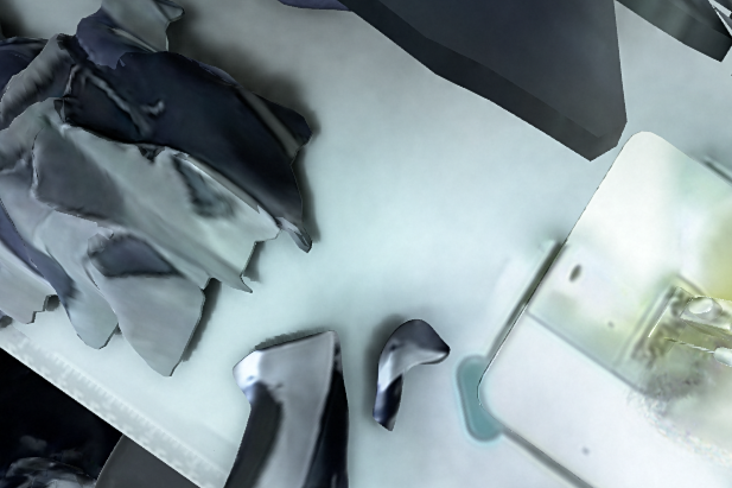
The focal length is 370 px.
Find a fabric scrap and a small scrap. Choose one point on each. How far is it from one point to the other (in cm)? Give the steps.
Fabric scrap: at (291, 395), depth ≈ 17.4 cm
Small scrap: at (418, 343), depth ≈ 16.8 cm
Offset across the image ≈ 6.5 cm
Depth offset = 17.4 − 16.8 = 0.6 cm
Distance = √(offset across the image² + depth offset²) = √(6.5² + 0.6²) = 6.5 cm
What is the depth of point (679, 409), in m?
0.187
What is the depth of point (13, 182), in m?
0.134
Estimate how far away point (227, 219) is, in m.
0.156
